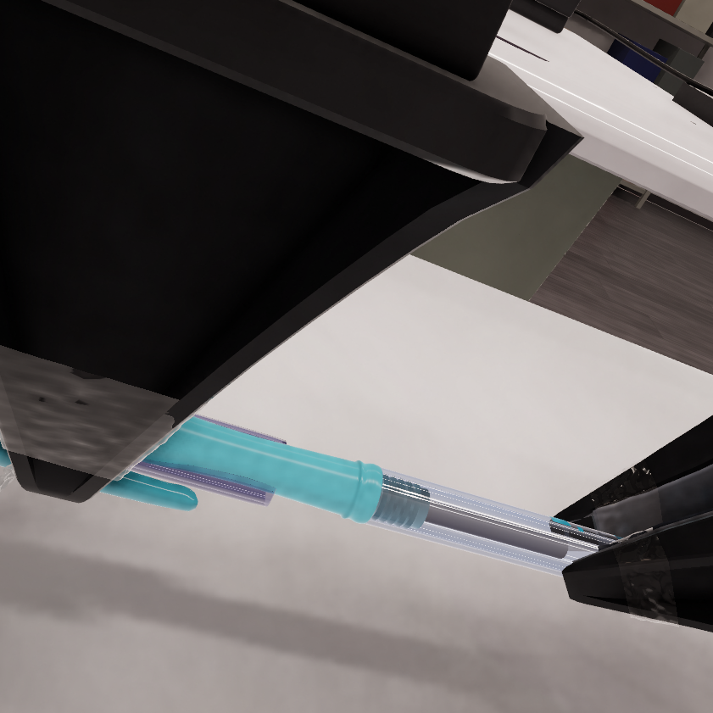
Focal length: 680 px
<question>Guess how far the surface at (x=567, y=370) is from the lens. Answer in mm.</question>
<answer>~296 millimeters.</answer>
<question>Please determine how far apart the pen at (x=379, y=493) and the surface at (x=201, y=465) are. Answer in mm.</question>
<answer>~29 millimeters.</answer>
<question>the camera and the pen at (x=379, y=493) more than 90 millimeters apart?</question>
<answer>Yep.</answer>
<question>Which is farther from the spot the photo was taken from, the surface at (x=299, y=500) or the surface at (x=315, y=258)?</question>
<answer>The surface at (x=299, y=500).</answer>
